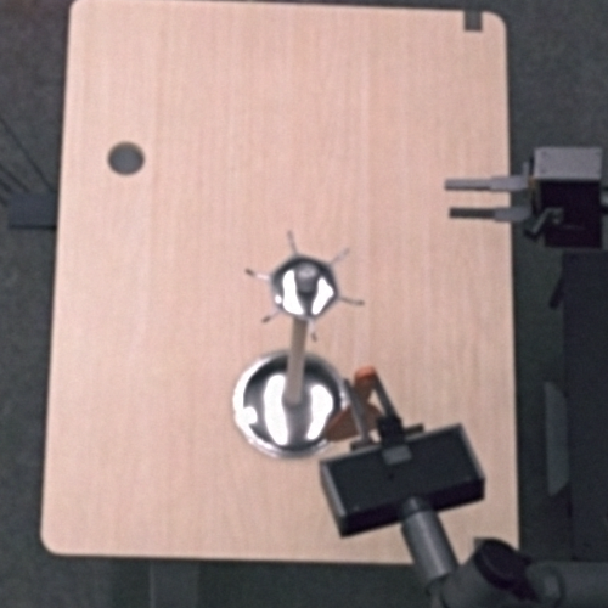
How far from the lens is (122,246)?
2.70 metres

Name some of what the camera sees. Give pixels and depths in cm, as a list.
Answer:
- silver metal utensil stand (274,392): 262.0 cm

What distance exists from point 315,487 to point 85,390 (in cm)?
31.9

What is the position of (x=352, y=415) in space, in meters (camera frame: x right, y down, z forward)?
(0.055, 0.127, 2.337)

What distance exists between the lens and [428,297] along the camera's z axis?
8.871 feet

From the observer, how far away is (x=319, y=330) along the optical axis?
2.68m

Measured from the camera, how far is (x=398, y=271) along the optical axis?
271.5cm

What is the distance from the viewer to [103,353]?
8.679ft

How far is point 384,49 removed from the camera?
2.84 metres

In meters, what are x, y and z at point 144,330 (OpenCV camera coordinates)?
(-0.208, 0.034, 2.661)

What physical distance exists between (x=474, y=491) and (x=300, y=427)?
484 mm

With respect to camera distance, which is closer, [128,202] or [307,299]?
[307,299]

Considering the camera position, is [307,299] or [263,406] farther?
[263,406]

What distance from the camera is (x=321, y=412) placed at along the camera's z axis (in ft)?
8.59

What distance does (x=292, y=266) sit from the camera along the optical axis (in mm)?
2275

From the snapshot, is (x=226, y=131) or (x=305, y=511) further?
(x=226, y=131)

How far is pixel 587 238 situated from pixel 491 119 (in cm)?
39.6

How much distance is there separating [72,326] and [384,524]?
0.66 metres
